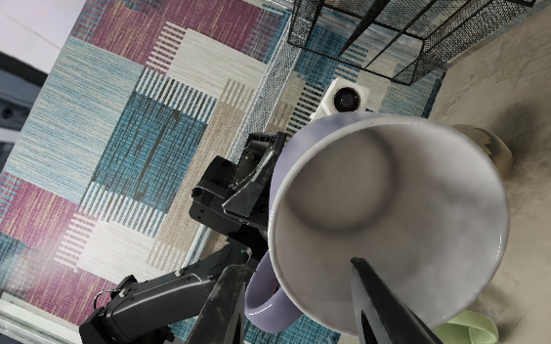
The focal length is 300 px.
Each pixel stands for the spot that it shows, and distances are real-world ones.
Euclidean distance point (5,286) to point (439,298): 1009 mm
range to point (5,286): 759 mm
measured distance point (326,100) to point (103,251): 756 mm
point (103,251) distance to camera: 768 mm
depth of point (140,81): 785 mm
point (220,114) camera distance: 790 mm
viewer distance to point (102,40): 785 mm
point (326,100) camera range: 246 mm
